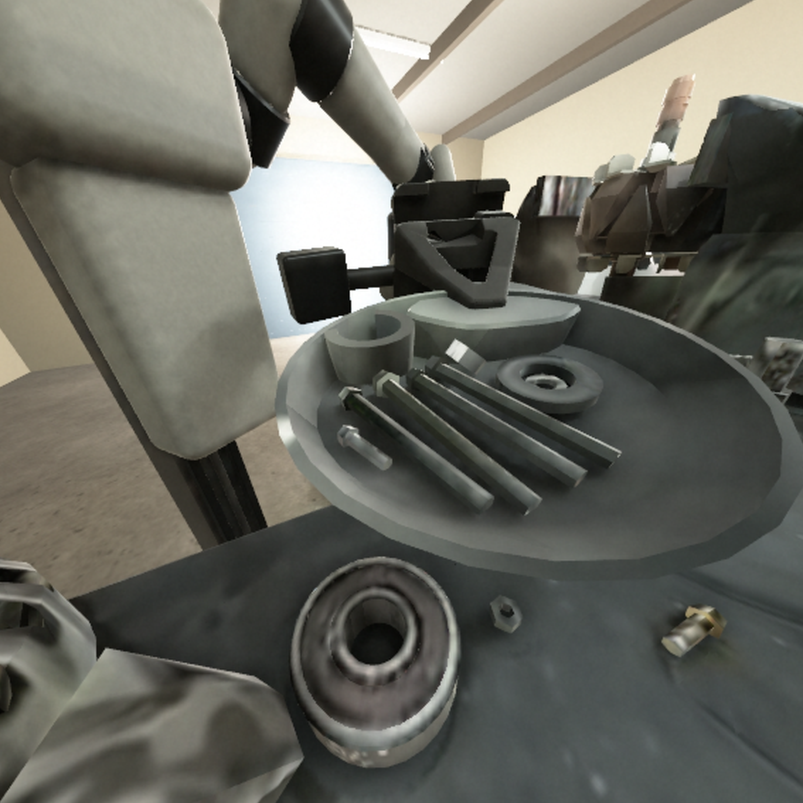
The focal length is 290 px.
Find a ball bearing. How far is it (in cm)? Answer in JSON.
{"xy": [342, 698], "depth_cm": 6.8}
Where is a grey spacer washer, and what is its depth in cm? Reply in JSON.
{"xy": [544, 398], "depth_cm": 8.7}
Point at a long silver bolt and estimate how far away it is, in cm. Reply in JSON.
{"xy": [424, 456], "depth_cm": 7.1}
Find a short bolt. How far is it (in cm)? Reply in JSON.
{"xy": [359, 442], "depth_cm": 7.8}
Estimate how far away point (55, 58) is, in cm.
18.4
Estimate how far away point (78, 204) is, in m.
0.226
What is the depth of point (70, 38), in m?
0.188
